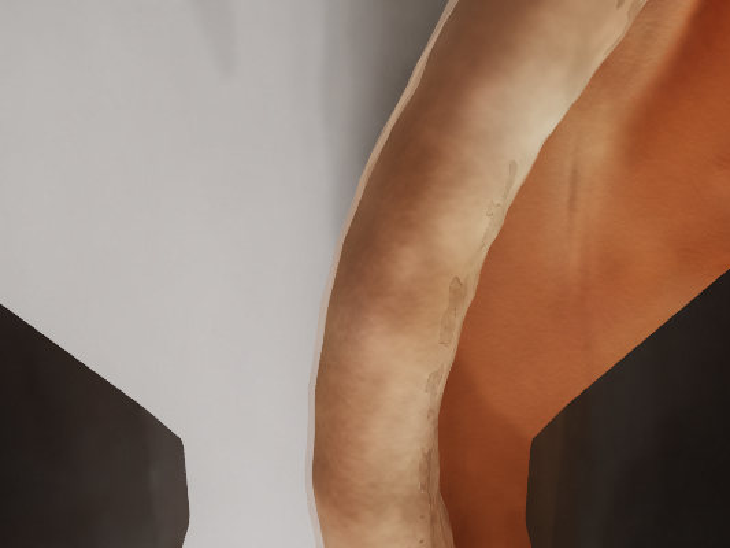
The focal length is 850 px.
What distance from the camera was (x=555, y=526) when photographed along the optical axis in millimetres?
86

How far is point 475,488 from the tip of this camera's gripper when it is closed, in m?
0.068

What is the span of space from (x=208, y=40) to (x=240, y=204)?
0.031 meters

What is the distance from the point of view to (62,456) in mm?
64

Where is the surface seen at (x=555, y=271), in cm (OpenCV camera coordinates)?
(3.5, 0.0, 15.6)

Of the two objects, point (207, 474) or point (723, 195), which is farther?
point (207, 474)

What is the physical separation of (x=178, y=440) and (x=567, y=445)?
4.4 cm

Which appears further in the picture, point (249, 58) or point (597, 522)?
point (249, 58)

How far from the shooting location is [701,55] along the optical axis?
0.146 meters

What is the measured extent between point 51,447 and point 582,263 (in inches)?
4.47

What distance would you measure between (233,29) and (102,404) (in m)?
0.099

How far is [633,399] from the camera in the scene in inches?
2.50

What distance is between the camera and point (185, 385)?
0.172 m

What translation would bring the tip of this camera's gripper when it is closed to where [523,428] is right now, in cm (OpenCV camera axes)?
(3.1, 0.5, 6.1)

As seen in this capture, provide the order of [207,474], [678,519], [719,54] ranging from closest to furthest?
[678,519]
[719,54]
[207,474]

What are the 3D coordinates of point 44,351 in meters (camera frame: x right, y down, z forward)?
(-0.023, 0.005, 0.061)

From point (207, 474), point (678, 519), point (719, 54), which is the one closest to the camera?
point (678, 519)

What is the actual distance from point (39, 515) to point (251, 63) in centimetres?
11.0

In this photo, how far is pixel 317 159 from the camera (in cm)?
16.0

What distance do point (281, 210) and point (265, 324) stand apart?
0.023 m

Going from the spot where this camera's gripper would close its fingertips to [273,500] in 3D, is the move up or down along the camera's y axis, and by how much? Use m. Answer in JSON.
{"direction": "down", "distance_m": 0.023}

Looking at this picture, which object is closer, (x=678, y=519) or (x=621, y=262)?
(x=678, y=519)

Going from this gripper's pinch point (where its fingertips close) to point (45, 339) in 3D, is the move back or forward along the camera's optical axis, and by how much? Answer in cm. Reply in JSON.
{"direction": "back", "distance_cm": 4.1}

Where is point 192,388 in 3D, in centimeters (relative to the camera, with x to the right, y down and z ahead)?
(-3.5, 2.3, 17.2)

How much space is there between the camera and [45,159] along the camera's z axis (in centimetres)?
16.2

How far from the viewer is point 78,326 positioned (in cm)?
17.0

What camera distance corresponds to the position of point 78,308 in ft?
0.554
